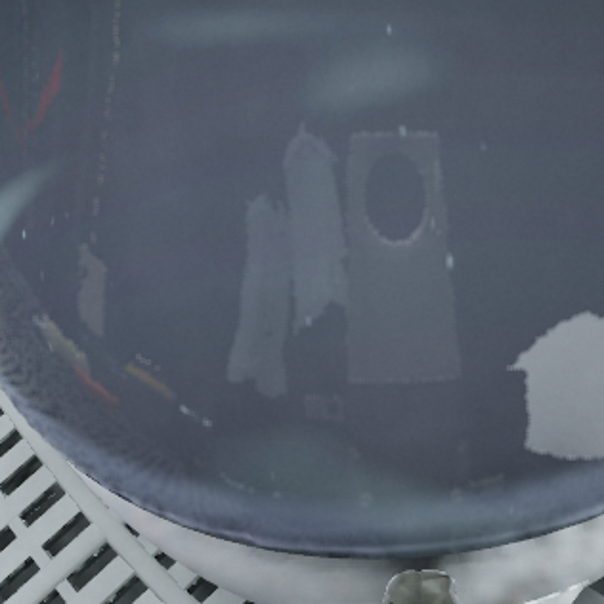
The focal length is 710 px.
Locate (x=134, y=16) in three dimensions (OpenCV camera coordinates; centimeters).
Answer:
(-2.1, -3.3, 7.9)

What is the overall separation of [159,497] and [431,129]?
0.199ft

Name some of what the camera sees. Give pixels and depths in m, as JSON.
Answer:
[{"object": "white helmet", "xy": [329, 33], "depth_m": 0.074}]

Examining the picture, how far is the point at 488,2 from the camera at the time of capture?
0.07m

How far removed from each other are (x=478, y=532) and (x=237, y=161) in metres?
0.05

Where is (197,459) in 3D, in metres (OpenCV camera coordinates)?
(-0.013, 0.020, 0.089)

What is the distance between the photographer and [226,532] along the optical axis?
93 millimetres

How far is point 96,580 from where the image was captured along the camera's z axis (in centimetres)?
17.4

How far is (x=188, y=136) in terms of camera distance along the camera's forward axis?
0.261ft

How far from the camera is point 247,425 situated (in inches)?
3.33

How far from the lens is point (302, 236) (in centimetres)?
7.8

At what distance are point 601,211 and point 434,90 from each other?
0.02m

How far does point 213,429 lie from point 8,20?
6.1 cm

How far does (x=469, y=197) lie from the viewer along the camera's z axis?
2.93 inches

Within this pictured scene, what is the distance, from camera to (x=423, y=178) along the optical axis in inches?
2.94
